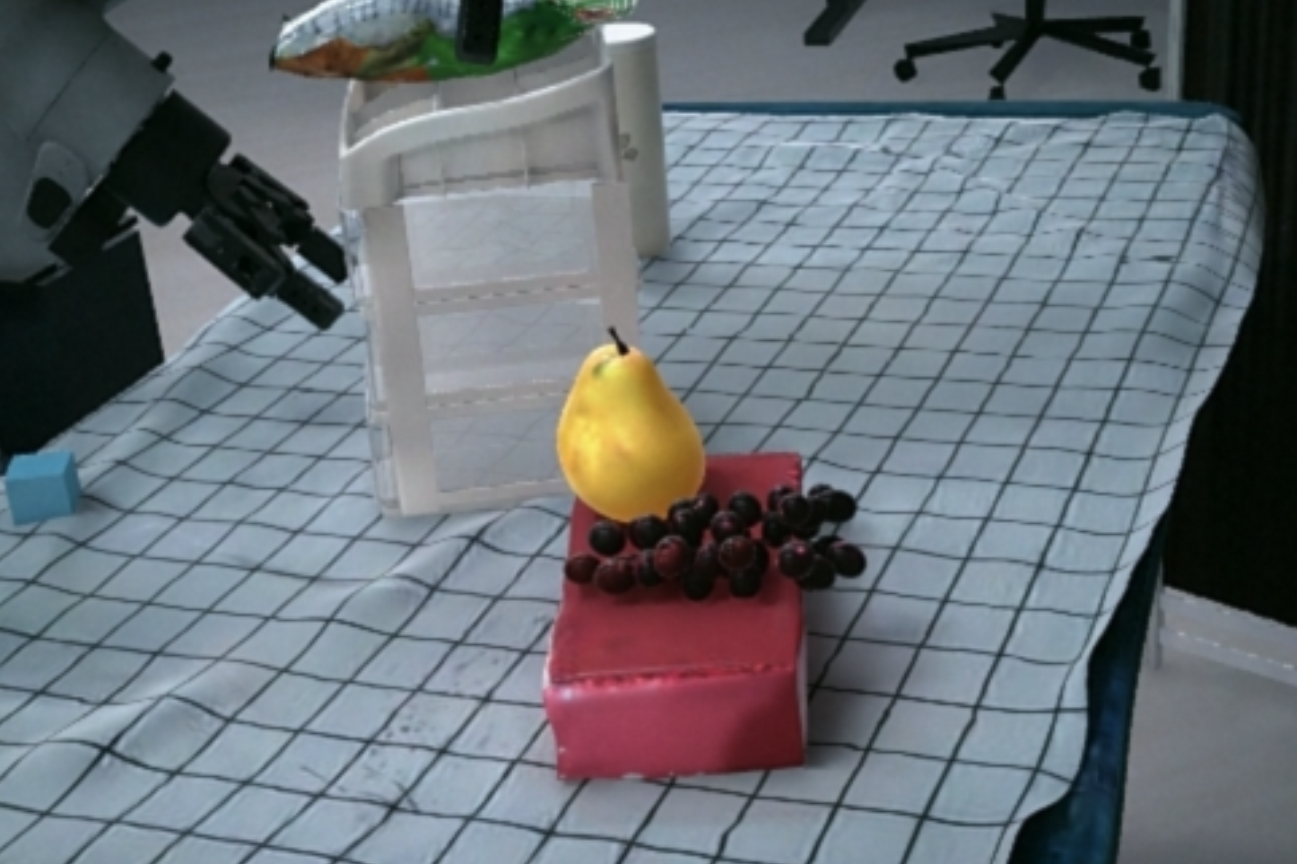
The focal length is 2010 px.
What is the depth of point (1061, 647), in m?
0.97
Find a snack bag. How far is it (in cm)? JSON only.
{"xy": [375, 25], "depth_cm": 110.7}
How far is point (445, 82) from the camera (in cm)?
117.9
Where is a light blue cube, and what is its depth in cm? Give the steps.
Pixel: (47, 488)
Opposite edges: (5, 493), (77, 478)
Size in pixels = sqrt((77 - 5)^2 + (493 - 478)^2) = 74 px
Physical size ≈ 4.4 cm
Depth = focal length * physical size / size in pixels = 2010 * 4.4 / 74 = 119.5 cm
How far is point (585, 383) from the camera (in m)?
1.00
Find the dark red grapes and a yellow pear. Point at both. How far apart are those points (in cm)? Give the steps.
Dark red grapes: at (819, 569), depth ≈ 92.2 cm
Yellow pear: at (609, 458), depth ≈ 99.1 cm
Difference across the image ≈ 11.1 cm
Depth difference = 99.1 - 92.2 = 6.9 cm
Straight-line distance = sqrt(difference across the image^2 + depth difference^2) = sqrt(11.1^2 + 6.9^2) = 13.1 cm
